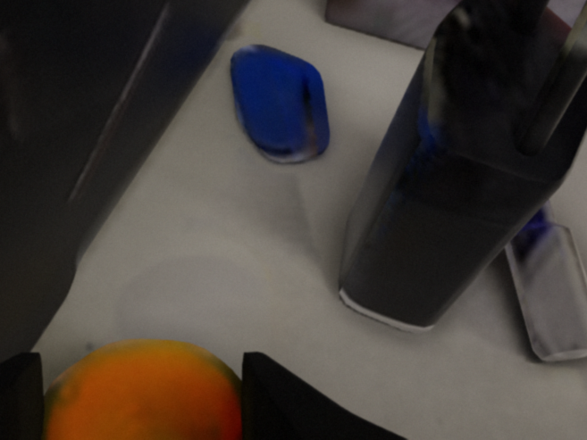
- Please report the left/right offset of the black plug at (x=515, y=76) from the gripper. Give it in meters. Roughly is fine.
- right 0.05 m
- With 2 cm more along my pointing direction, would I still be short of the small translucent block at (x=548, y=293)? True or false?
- true
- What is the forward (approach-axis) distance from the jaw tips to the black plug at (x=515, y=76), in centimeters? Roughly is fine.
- about 2 cm
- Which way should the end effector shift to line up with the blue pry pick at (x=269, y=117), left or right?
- right
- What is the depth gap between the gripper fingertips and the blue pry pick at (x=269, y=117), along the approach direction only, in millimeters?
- about 82 mm
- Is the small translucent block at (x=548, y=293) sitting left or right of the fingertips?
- right
